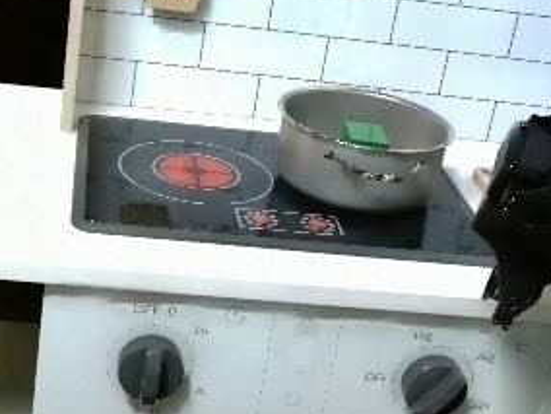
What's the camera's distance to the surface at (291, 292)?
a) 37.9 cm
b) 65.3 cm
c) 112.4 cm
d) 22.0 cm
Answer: b
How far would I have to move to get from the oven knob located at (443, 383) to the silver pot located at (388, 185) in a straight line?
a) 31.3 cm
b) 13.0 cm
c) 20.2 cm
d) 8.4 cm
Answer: b
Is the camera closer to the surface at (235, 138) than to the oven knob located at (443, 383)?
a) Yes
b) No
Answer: b
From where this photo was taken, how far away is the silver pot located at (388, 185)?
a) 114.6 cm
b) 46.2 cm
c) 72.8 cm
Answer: c
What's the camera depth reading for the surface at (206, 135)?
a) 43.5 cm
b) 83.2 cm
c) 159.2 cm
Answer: b
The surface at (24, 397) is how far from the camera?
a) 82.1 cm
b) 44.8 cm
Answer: a
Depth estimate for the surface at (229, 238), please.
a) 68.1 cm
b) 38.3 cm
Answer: a
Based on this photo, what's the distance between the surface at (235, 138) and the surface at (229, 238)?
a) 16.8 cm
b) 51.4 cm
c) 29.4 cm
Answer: a
